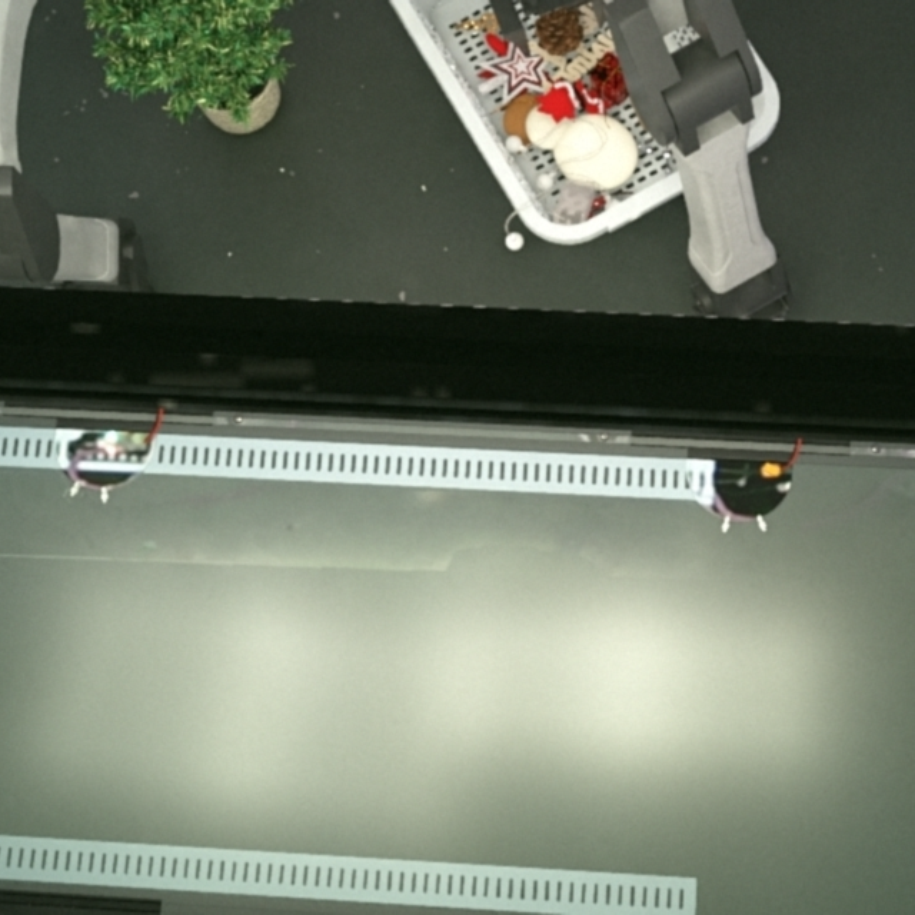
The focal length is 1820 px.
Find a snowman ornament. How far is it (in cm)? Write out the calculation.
Location: (535, 125)
Endpoints: (526, 94), (633, 171)
Span in pixels = √((633 − 526)² + (171 − 94)²) = 132 px
Actual span ≈ 13.5 cm
Distance = focal length × actual span / span in pixels = 1820 × 13.5 / 132 = 186.1 cm
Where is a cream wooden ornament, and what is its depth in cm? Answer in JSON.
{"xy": [592, 59], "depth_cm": 181.4}
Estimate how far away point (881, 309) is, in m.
1.76
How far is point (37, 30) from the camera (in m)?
1.87
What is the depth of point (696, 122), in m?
1.44
